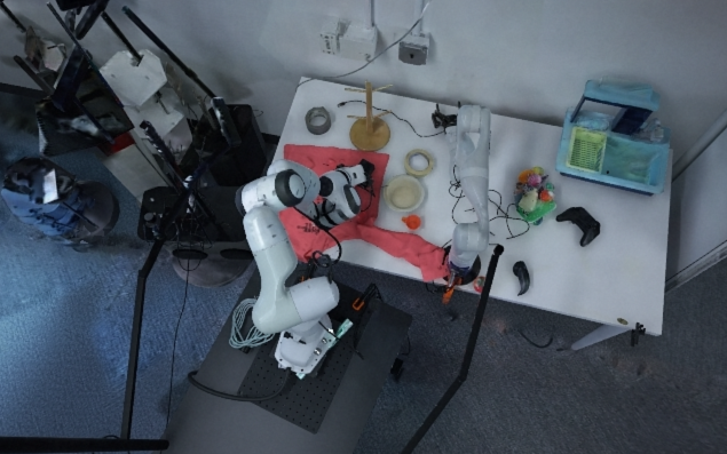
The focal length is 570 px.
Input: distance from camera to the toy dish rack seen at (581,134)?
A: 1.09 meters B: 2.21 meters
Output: B
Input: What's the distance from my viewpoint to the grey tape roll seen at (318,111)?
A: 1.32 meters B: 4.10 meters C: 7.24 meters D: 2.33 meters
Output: D
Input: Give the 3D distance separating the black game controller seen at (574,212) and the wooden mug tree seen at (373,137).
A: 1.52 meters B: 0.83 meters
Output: B
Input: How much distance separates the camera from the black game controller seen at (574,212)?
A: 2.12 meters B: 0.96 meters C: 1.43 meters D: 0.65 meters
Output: A
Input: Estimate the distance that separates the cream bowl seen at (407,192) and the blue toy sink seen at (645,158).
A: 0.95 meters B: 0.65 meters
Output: A
